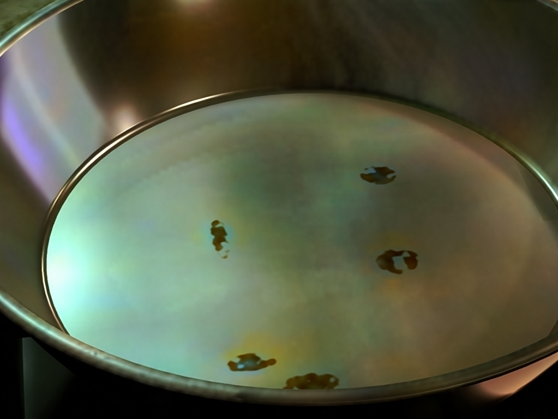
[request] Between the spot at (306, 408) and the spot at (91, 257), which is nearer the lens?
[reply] The spot at (306, 408).
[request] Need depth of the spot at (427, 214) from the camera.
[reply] 56.8 centimetres.
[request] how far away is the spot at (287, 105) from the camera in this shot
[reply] 62.6 centimetres.
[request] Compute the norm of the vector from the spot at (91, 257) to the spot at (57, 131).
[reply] 6.3 centimetres.
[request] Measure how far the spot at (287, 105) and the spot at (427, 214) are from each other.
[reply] 9.1 centimetres.
